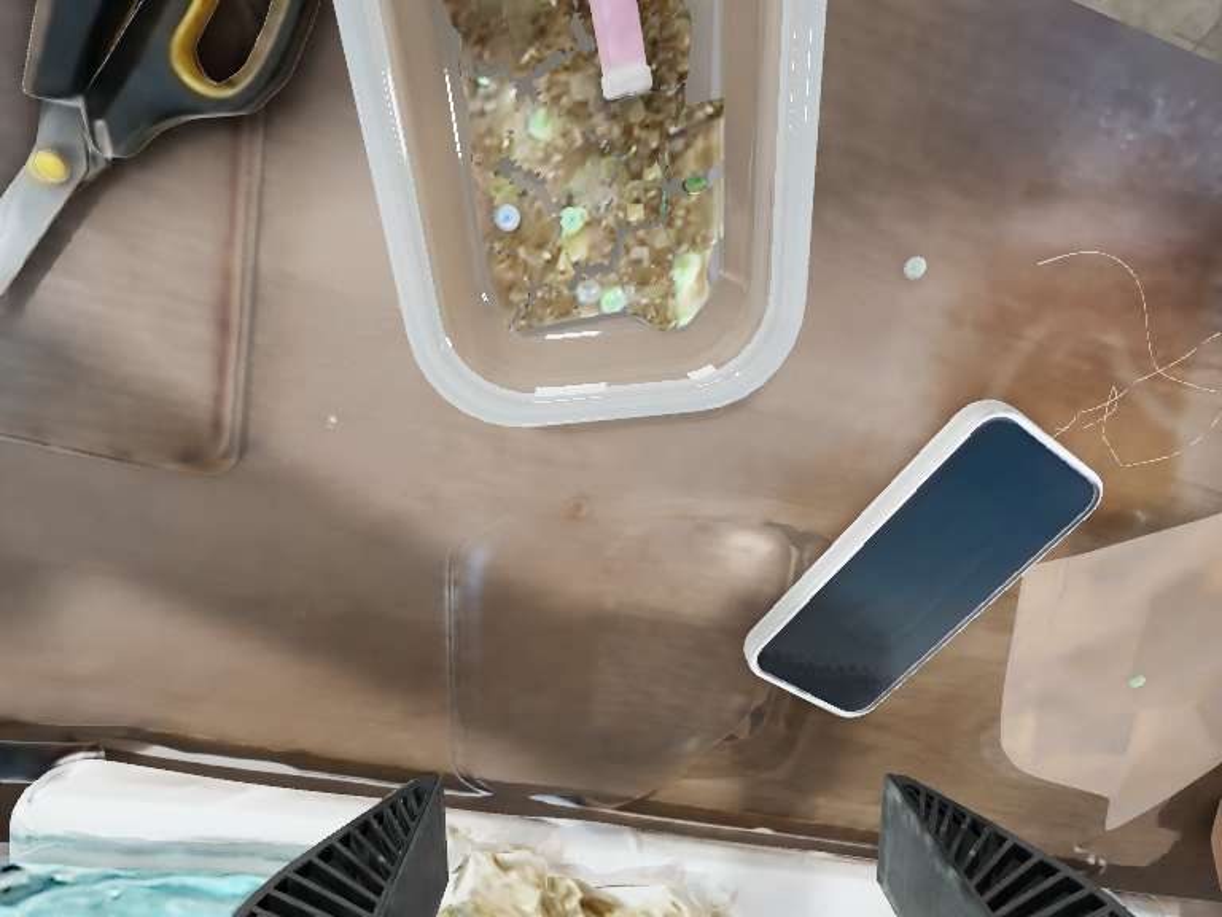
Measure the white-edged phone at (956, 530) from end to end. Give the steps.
True size ≈ 15.9 cm
Opposite edges: (794, 693), (1050, 437)
Size in pixels = sqrt((1050 - 794)^2 + (693 - 437)^2) = 362 px
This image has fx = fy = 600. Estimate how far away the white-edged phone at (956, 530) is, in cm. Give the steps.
Distance = focal length * true size / size in pixels = 600 * 15.9 / 362 = 26.4 cm
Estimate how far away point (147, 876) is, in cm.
23.1
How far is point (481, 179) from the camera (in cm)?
18.8
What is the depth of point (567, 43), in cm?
17.4
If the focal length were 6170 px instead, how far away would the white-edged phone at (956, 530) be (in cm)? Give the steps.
Distance = focal length * true size / size in pixels = 6170 * 15.9 / 362 = 271.0 cm
